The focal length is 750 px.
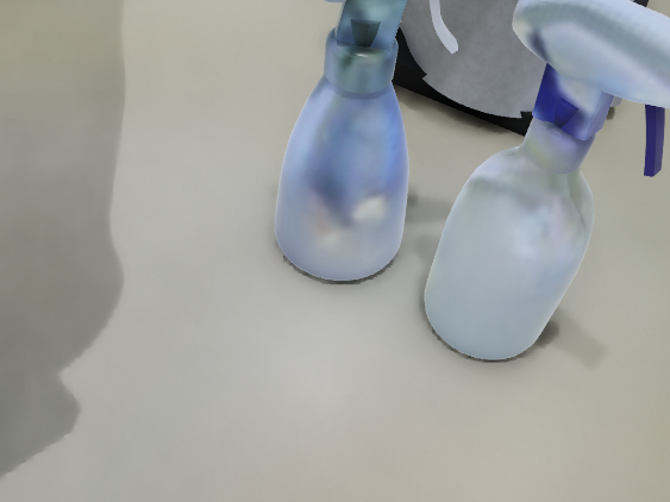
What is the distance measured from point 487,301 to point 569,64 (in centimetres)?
12.4

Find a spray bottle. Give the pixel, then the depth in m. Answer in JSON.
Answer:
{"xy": [507, 224], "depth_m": 0.325}

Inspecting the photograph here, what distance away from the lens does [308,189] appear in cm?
37.8

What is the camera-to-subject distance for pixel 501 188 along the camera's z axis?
1.071 feet

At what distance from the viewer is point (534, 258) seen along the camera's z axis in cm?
32.9

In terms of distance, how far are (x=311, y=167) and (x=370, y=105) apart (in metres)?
0.045

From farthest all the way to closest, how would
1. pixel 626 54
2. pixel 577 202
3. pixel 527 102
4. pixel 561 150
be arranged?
pixel 527 102
pixel 577 202
pixel 561 150
pixel 626 54

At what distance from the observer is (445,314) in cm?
38.5

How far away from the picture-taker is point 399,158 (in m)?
0.375

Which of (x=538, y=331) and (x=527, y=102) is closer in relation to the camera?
(x=538, y=331)

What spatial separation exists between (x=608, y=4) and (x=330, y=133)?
0.141 meters

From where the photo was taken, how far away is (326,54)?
33.8 centimetres

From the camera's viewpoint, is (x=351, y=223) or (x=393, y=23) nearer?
(x=393, y=23)

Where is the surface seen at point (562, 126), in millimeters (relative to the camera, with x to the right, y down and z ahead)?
(92, -50, 298)

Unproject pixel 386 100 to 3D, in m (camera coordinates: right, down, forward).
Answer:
(0.024, -0.072, 0.352)

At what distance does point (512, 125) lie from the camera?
51.0 cm

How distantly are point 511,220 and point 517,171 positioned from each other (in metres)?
0.021

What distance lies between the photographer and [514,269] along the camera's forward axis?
0.335 meters
